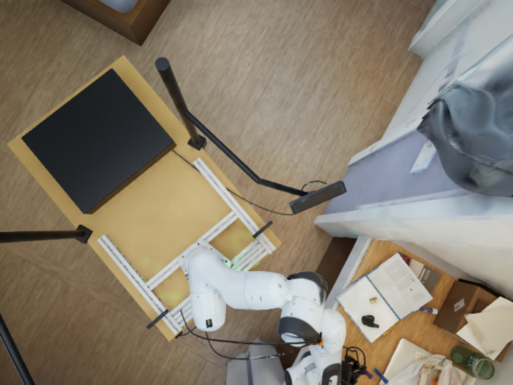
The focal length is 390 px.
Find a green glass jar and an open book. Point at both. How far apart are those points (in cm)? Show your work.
Green glass jar: pixel (466, 353), depth ≈ 154.1 cm
Open book: pixel (389, 286), depth ≈ 160.5 cm
Offset across the image ≈ 38.0 cm
Depth offset = 160.5 - 154.1 = 6.4 cm
Total distance = √(offset across the image² + depth offset²) = √(38.0² + 6.4²) = 38.5 cm
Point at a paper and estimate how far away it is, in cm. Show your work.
Position in the image: (490, 333)
Edge pixels: (488, 311), (495, 350)
Span in pixels = √((495 - 488)² + (350 - 311)²) = 40 px
Actual span ≈ 14.7 cm
Depth = focal length · actual span / span in pixels = 390 · 14.7 / 40 = 143.3 cm
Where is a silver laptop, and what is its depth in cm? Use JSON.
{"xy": [414, 353], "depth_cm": 161.5}
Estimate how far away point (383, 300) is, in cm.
161.3
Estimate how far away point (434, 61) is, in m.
2.263
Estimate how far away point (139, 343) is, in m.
2.274
